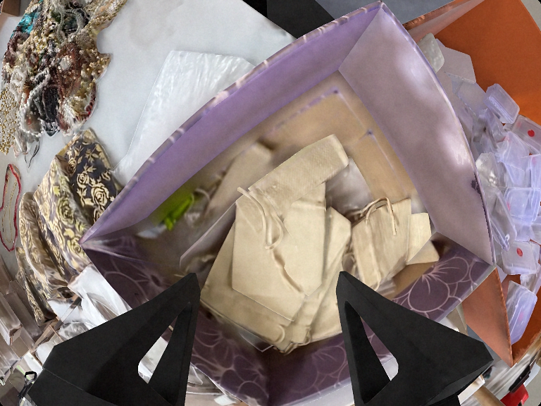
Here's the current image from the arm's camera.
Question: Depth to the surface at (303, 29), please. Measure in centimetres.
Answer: Close to 59.6 cm.

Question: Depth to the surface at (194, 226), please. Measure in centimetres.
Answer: Close to 21.2 cm.

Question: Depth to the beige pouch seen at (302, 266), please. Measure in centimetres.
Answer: Close to 17.9 cm.

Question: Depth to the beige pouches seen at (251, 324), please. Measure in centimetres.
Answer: Close to 19.0 cm.

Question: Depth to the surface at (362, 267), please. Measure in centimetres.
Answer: Close to 19.5 cm.

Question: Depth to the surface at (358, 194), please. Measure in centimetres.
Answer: Close to 19.3 cm.

